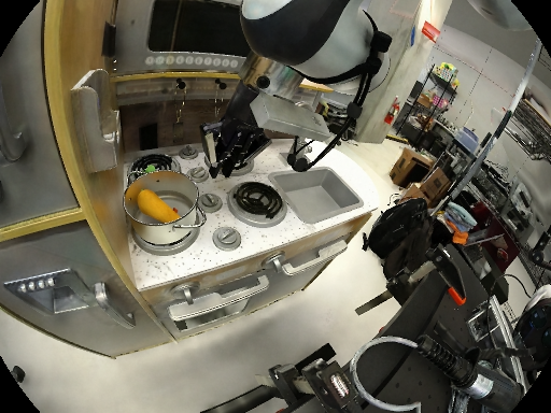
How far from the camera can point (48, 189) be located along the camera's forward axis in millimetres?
105

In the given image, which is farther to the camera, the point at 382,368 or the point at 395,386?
the point at 382,368

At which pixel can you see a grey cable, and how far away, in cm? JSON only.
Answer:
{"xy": [357, 385], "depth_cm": 10.8}

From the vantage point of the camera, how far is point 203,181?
47.7 cm

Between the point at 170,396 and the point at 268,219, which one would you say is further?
the point at 170,396

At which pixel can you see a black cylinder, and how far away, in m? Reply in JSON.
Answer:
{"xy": [454, 366], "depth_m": 0.122}

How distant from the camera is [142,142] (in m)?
0.477

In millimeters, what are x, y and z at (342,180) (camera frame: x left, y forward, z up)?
(-213, 656, 83)

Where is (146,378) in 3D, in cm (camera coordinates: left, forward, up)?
(46.4, 50.4, -62.0)

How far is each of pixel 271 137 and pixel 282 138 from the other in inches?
1.89

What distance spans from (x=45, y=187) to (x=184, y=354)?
0.787m

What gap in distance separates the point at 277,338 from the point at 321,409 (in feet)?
2.481

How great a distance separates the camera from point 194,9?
219 mm

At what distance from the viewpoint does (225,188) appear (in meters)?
0.481

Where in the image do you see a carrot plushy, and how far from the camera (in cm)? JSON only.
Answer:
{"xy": [151, 200], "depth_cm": 31.9}

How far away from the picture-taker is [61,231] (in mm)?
138

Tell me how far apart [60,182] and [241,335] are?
2.733 feet

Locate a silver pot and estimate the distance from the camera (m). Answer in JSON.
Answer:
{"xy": [168, 189], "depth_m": 0.379}

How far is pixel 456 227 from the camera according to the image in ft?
2.953

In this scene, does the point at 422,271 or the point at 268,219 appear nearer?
the point at 422,271

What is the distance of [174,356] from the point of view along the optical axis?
60.5 cm
